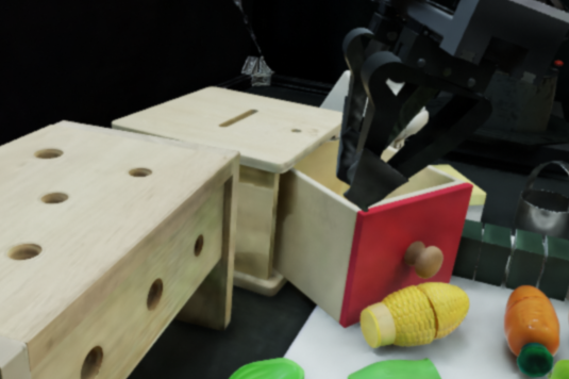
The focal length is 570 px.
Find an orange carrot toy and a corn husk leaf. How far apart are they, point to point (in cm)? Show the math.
Orange carrot toy: pixel (535, 328), depth ≈ 36.6 cm
Corn husk leaf: pixel (388, 377), depth ≈ 34.4 cm
Offset across the image ≈ 10.0 cm
Depth offset = 36.6 − 34.4 = 2.2 cm
Total distance = √(offset across the image² + depth offset²) = √(10.0² + 2.2²) = 10.2 cm
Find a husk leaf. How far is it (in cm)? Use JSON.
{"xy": [270, 378], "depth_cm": 34.2}
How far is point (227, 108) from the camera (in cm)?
50.7
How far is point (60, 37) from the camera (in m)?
0.612
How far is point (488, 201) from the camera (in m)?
0.641
